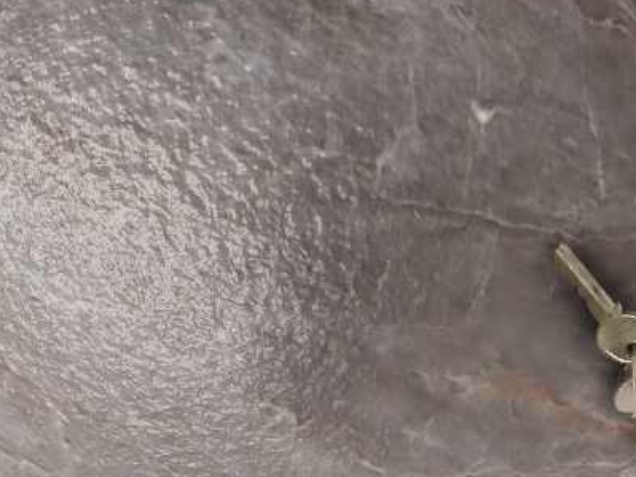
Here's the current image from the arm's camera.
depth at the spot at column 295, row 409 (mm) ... 130
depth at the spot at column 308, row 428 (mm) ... 132
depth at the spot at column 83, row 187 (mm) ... 111
